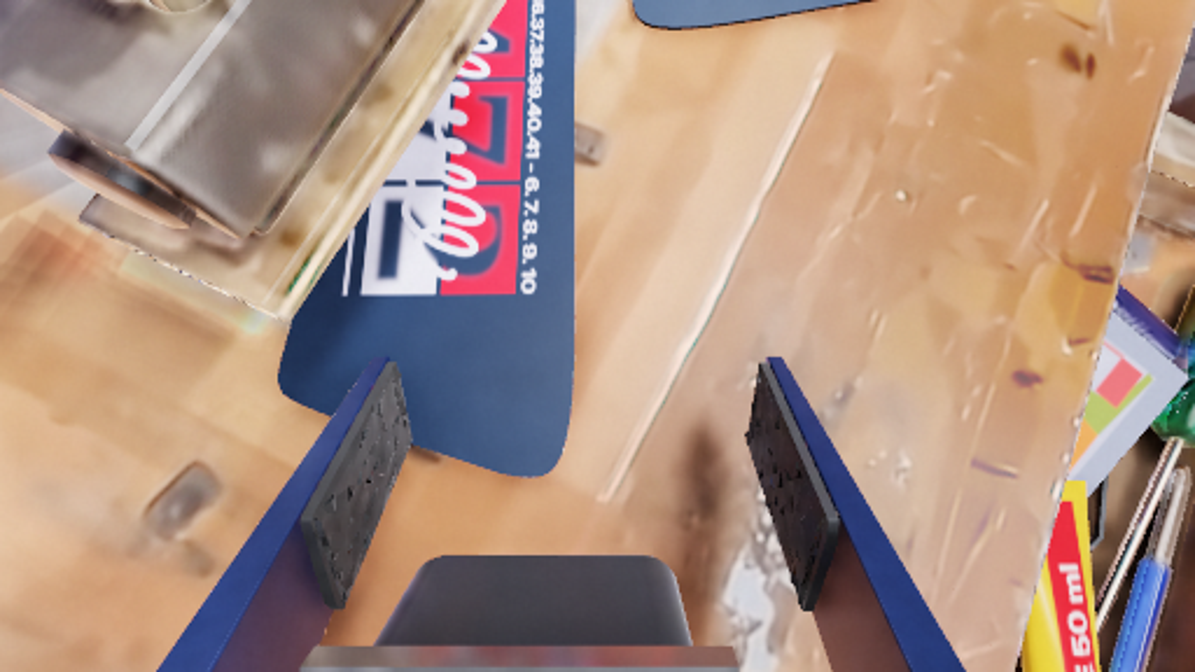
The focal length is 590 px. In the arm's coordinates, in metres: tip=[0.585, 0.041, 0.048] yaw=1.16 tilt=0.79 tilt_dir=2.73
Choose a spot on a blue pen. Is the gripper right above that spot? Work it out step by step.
Blue pen: at (1144, 593)
Where the gripper would land: (581, 415)
Offset right in the image: about 0.243 m
Offset up in the image: about -0.064 m
Image right, in the arm's axes = (cos(yaw), sin(yaw)) = (cos(1.16), sin(1.16)) = (0.399, 0.917)
Image up, in the arm's axes = (-sin(yaw), cos(yaw)) = (-0.917, 0.399)
Move = offset right * image right + offset up * image up = 0.243 * (0.399, 0.917) + (-0.064) * (-0.917, 0.399) = (0.156, 0.197) m
Target = tip + move = (0.585, 0.041) + (0.156, 0.197) = (0.741, 0.238) m
Length of the move = sqrt(0.156^2 + 0.197^2) = 0.251 m
Lined up (within 0.02 m)? 0.251 >= 0.02, so no
